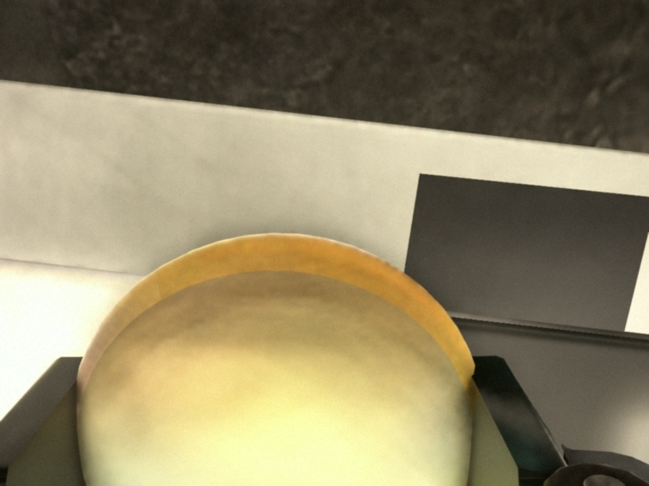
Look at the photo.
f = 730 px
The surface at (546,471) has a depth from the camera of 3.2 inches.
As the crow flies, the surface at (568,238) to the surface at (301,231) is 2.1 inches.
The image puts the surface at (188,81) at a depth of 35.5 inches.
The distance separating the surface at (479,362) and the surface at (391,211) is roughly 1.6 inches.
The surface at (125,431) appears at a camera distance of 4.1 inches.
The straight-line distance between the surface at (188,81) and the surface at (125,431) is 33.2 inches.
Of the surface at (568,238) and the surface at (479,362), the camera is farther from the surface at (568,238).
